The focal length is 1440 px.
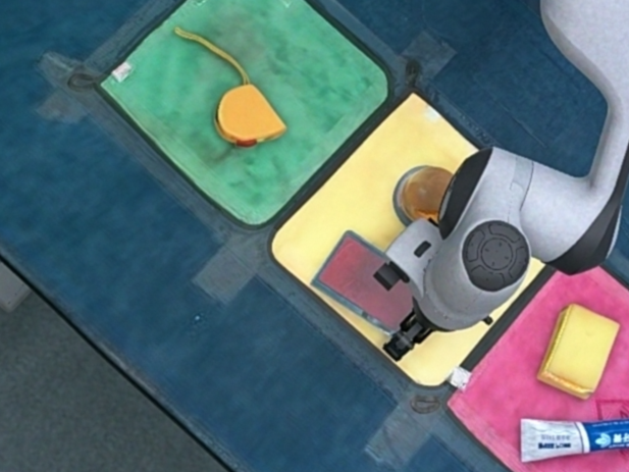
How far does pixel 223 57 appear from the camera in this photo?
6.037ft

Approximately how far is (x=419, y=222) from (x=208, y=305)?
30.5 centimetres

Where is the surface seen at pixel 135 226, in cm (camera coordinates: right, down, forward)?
(-22.0, -1.1, 176.9)

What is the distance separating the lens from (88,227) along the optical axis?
175.9 cm

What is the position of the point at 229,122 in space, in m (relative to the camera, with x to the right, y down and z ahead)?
(-0.105, -0.140, 1.789)

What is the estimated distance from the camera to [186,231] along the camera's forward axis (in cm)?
177.7

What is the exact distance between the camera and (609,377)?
180.8 centimetres

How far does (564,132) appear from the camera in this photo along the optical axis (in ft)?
6.201

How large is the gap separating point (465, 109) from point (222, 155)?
0.324 metres

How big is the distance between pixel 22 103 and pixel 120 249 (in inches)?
8.71

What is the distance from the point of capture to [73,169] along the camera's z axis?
1.776 metres

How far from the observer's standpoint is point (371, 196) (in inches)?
71.73

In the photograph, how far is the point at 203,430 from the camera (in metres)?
1.717

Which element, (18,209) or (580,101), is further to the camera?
(580,101)

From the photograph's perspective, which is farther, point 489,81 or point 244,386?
point 489,81

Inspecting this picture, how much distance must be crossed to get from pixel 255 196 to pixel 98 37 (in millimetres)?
285
